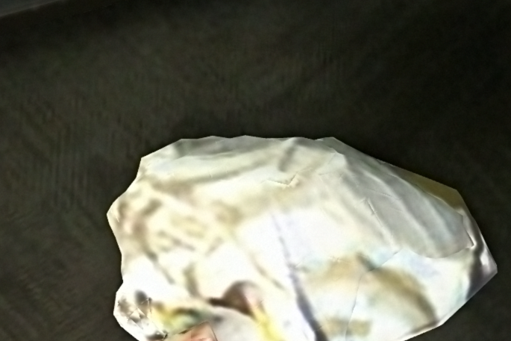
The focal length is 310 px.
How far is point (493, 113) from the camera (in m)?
0.438
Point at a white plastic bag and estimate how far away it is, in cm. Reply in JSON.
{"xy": [262, 285], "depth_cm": 33.9}
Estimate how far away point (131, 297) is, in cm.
32.6
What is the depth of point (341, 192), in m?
0.319
